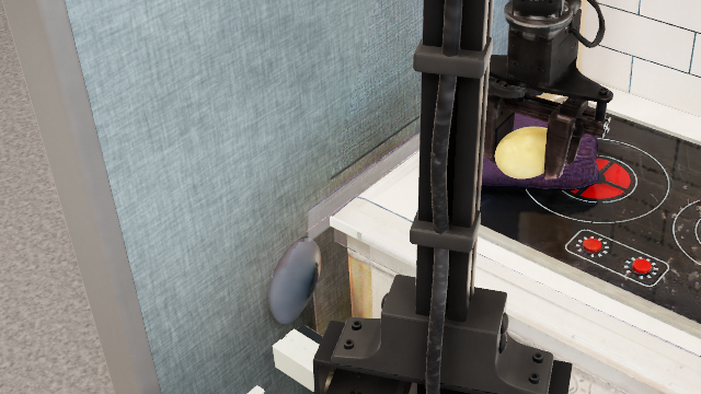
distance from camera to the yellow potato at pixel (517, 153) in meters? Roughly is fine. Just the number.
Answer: 0.65
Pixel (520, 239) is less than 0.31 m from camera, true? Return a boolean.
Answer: false
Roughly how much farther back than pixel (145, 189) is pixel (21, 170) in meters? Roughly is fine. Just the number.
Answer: 1.25
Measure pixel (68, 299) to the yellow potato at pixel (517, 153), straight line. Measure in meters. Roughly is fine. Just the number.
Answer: 1.17
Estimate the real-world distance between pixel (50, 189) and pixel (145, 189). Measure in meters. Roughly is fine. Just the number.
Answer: 1.27
